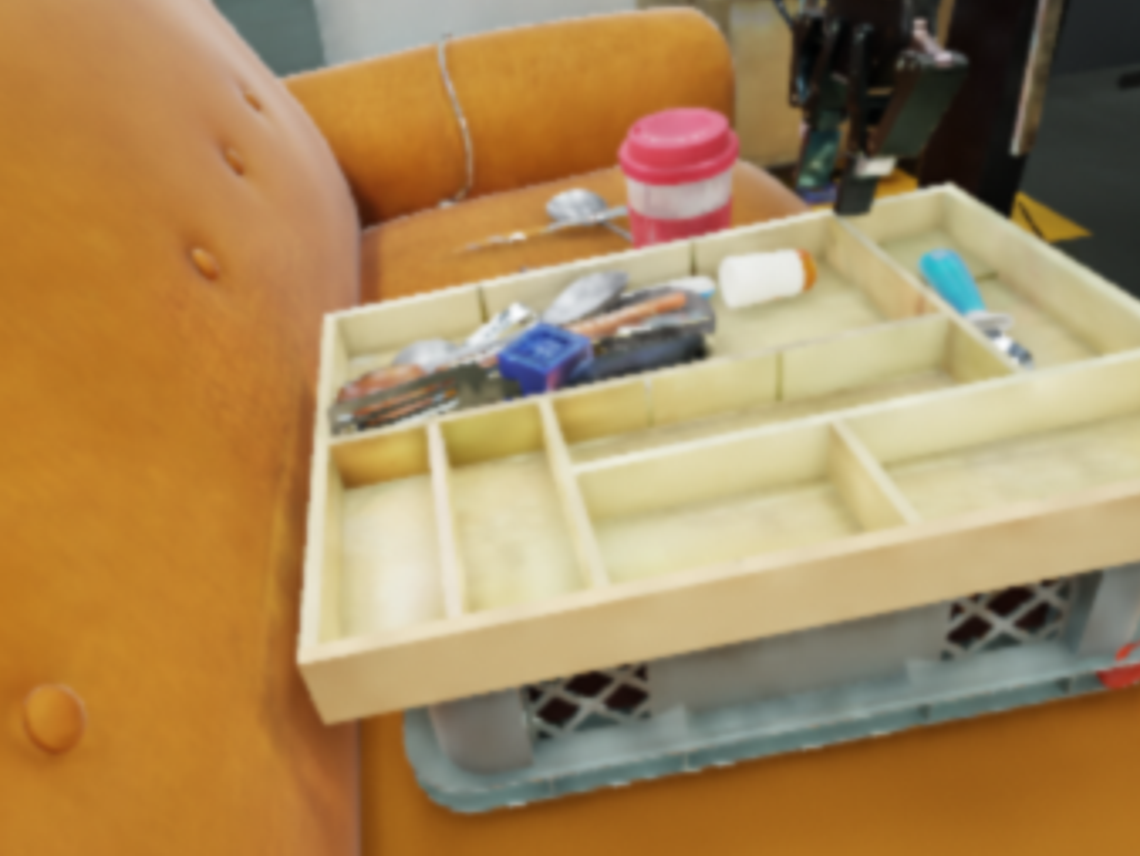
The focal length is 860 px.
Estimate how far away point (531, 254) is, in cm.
94.9
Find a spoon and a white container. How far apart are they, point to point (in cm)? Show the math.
Spoon: at (581, 291), depth ≈ 58.4 cm
White container: at (753, 278), depth ≈ 56.0 cm
Gap across the image ≈ 10.8 cm
Depth gap = 58.4 - 56.0 = 2.4 cm
Total distance = √(gap across the image² + depth gap²) = √(10.8² + 2.4²) = 11.1 cm
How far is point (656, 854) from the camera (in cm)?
42.0
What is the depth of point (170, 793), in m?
0.300
